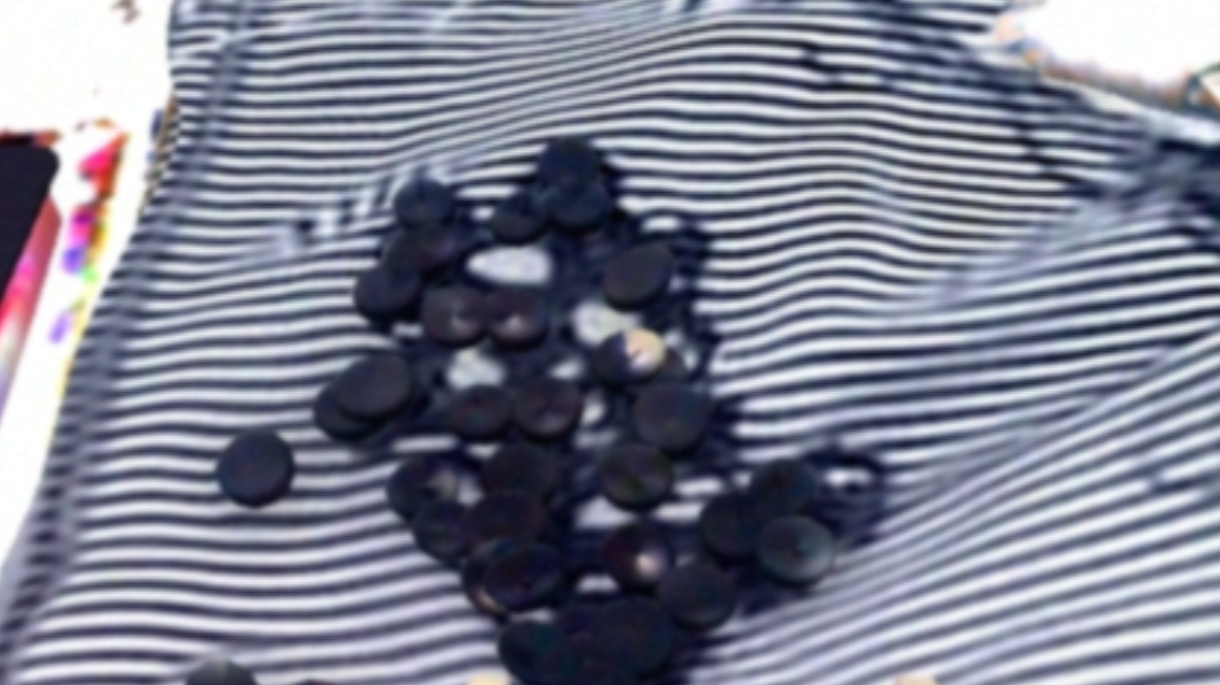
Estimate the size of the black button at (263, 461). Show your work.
Physical size: about 1.5 cm
Edge pixels: (229, 496), (284, 441)
Size in pixels = sqrt((284 - 229)^2 + (496 - 441)^2) = 78 px
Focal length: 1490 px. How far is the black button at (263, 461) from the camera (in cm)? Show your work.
Distance from the camera = focal length * physical size / size in pixels = 1490 * 1.5 / 78 = 28.7 cm
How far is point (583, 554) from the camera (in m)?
0.27
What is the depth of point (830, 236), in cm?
30.3
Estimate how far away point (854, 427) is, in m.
0.29
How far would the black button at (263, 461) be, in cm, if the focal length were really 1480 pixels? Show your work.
Distance from the camera = focal length * physical size / size in pixels = 1480 * 1.5 / 78 = 28.5 cm
